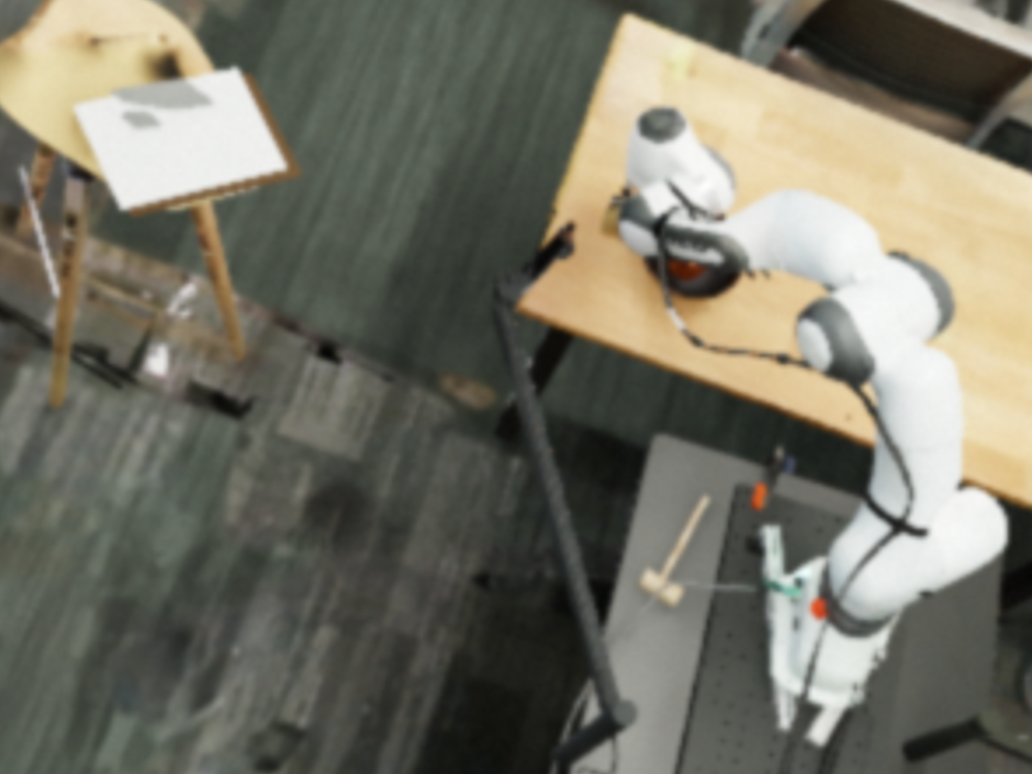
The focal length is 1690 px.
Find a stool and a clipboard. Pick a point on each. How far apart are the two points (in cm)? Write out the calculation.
Stool: at (71, 26), depth ≈ 268.1 cm
Clipboard: at (225, 155), depth ≈ 262.0 cm
Difference across the image ≈ 33.0 cm
Depth difference = 268.1 - 262.0 = 6.1 cm
Distance = √(difference across the image² + depth difference²) = √(33.0² + 6.1²) = 33.6 cm
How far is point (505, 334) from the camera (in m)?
2.362
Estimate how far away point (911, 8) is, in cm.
280.8
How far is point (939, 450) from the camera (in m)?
2.125
